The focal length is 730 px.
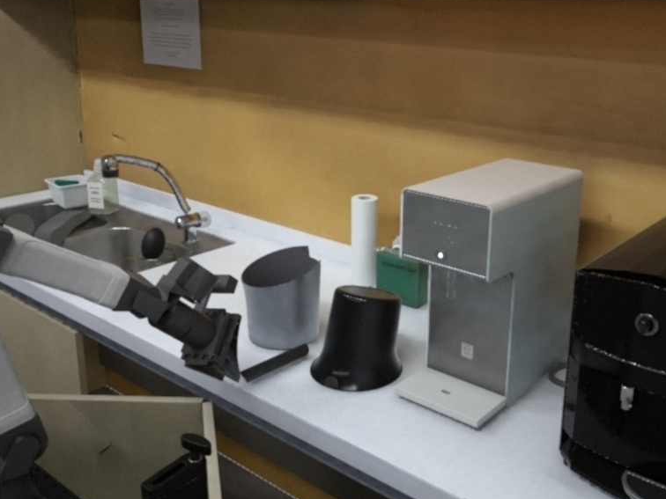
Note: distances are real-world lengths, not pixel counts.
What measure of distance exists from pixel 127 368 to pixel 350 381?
177.0cm

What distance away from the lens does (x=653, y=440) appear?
0.968 meters

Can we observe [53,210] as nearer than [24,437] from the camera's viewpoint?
No

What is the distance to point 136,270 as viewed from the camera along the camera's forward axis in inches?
91.68

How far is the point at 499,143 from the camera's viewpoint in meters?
1.553

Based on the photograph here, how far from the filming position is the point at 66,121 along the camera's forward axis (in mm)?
2697

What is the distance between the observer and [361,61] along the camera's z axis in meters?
1.764

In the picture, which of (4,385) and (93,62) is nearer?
(4,385)

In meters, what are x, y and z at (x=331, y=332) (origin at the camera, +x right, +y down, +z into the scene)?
(0.000, 0.151, 1.363)

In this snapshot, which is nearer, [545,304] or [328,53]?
[545,304]

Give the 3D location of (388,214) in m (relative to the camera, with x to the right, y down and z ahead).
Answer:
(0.140, -0.090, 1.826)

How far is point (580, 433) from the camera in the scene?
105.4 centimetres

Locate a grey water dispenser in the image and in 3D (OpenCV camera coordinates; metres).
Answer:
[512, 284], at (0.298, 0.058, 1.187)

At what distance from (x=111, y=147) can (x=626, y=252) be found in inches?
80.05

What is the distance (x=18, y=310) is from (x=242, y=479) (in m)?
0.938

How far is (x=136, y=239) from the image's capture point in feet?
7.496

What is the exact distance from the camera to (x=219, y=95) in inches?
85.36

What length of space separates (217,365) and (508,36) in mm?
876
